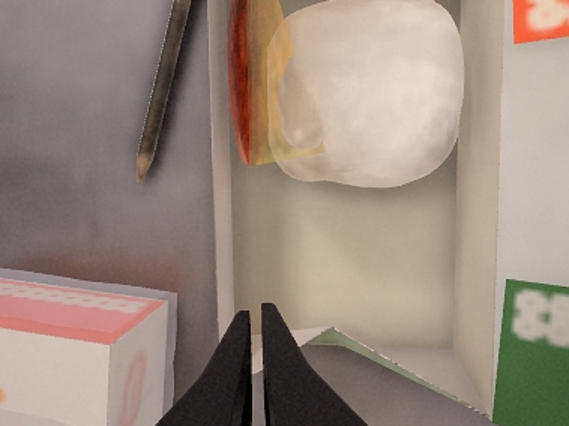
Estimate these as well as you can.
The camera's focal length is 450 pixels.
whats the distance gripper tips -> the sauce packet -> 108 millimetres
From the tips of the fingers, how far forward along the approach axis is the dark pencil? -> 129 millimetres
pointing at the dark pencil: required horizontal and vertical move -> 35 millimetres to the left, then 56 millimetres up
